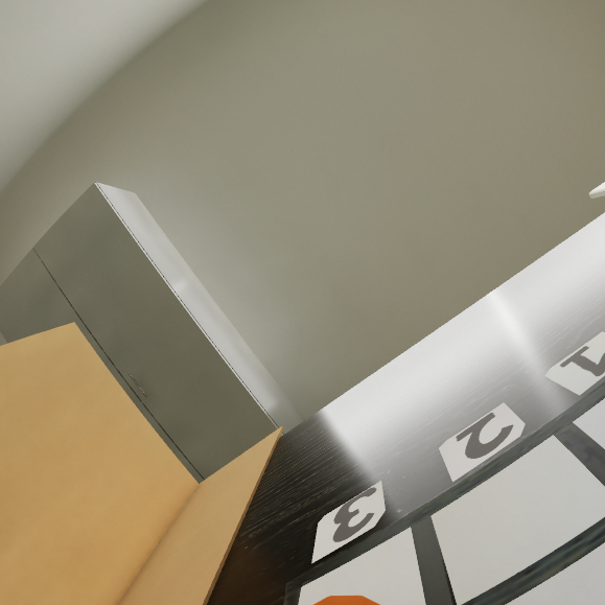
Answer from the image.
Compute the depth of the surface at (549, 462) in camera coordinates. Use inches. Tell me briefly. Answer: The distance between the lens and the surface at (549, 462) is 8.7 in.
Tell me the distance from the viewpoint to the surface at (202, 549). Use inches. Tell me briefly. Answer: Looking through the camera, the surface at (202, 549) is about 17.6 in away.
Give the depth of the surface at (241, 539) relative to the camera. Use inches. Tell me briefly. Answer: The surface at (241, 539) lies at roughly 16.2 in from the camera.
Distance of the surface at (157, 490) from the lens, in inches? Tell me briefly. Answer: In this image, the depth of the surface at (157, 490) is roughly 26.1 in.
